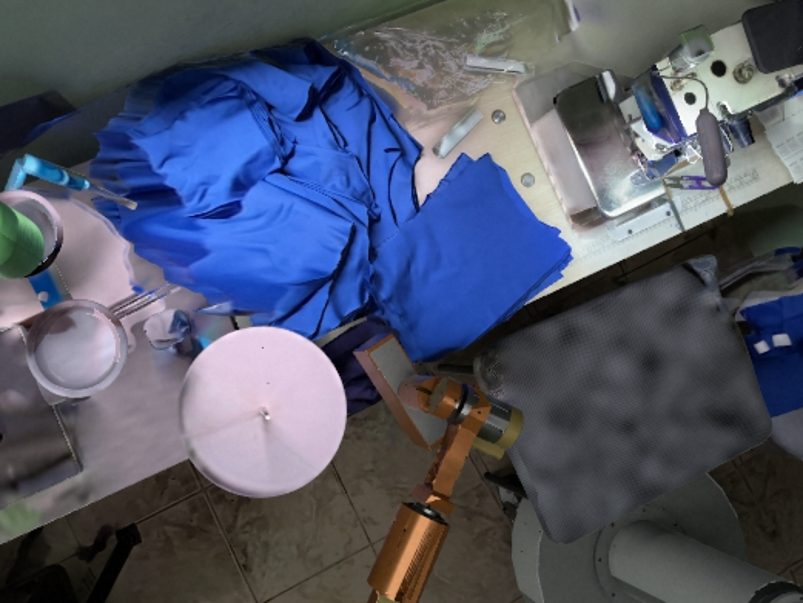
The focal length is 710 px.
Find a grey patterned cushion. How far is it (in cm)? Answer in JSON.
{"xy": [649, 404], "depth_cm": 143.8}
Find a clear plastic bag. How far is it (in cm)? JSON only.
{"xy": [430, 80], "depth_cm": 121.6}
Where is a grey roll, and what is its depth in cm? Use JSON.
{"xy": [444, 150], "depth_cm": 119.4}
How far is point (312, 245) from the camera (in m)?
1.074
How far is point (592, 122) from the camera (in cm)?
114.7
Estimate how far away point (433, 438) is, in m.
0.919
